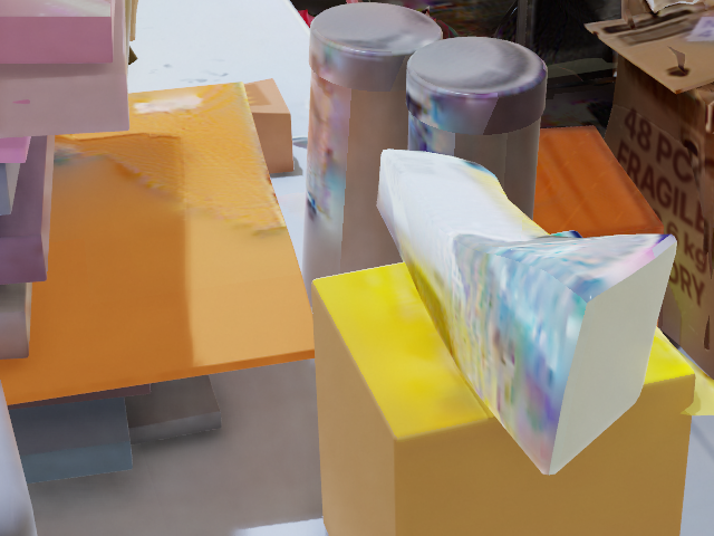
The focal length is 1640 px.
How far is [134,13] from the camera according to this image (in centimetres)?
74.3

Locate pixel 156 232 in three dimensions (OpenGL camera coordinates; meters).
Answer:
(-0.074, 0.013, -0.609)

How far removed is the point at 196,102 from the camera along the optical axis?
69.5 cm

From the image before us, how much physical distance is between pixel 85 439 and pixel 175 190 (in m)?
0.116

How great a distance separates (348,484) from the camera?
50.8 cm

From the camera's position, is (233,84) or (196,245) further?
(233,84)

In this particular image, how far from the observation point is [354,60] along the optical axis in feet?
1.980

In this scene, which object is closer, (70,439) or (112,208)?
(70,439)

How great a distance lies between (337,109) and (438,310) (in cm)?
16.4

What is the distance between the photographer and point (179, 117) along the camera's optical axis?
68.3cm

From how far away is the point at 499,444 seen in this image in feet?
1.485

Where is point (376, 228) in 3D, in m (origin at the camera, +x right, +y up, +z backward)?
(0.008, 0.015, -0.640)

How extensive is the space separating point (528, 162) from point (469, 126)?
3.2 centimetres

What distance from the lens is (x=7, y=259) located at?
0.529 metres

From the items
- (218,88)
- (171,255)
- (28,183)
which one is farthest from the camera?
(218,88)

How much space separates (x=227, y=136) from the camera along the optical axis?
2.196 ft

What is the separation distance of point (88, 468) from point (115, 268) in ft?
0.241

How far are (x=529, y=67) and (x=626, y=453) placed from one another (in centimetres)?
17.5

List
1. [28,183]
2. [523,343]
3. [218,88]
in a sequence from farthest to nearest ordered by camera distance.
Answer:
[218,88]
[28,183]
[523,343]

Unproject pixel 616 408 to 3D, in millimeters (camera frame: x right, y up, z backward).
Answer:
(67, -36, -427)

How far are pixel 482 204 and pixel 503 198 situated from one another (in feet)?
0.053

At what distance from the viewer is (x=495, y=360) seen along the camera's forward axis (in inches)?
17.02

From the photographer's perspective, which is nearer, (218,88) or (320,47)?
(320,47)
